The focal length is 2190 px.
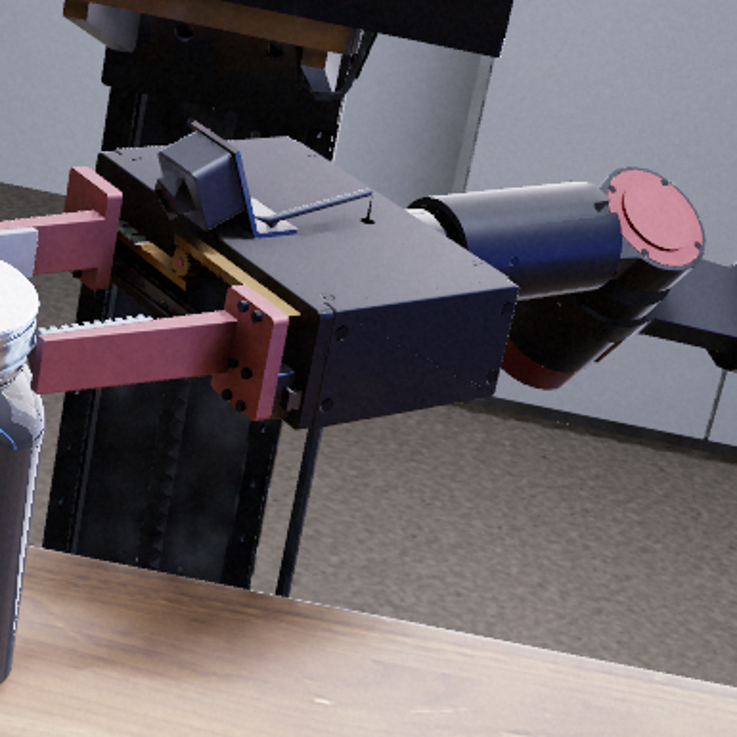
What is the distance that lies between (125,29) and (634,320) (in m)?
0.419

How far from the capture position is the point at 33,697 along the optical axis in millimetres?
727

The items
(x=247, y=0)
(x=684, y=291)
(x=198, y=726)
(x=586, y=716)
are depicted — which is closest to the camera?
(x=198, y=726)

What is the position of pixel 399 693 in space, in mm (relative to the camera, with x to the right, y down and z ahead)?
(11, 114, 770)

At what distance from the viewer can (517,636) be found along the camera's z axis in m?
2.536

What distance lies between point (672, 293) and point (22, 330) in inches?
13.51

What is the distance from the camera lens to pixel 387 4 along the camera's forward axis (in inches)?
40.22

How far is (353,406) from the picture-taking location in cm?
73.0

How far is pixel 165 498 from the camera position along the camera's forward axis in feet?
4.672

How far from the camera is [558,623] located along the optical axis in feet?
8.468

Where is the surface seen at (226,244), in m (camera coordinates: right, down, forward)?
(-0.048, -0.042, 0.738)

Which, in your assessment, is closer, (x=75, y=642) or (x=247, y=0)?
(x=75, y=642)

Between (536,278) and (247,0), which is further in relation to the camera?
(247,0)

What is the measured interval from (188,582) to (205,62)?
519mm

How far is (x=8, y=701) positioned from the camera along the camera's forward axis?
722 millimetres

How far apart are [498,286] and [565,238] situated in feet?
0.309

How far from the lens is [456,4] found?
1019mm

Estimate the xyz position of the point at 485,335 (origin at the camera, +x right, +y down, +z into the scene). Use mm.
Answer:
(40, -11, 754)

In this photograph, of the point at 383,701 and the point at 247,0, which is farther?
the point at 247,0

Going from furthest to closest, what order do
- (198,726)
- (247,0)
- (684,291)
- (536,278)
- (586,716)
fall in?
(247,0) → (684,291) → (536,278) → (586,716) → (198,726)

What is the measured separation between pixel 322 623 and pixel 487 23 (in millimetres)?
343

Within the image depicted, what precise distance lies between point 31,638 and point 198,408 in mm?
671

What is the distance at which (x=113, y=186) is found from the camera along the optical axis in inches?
30.45
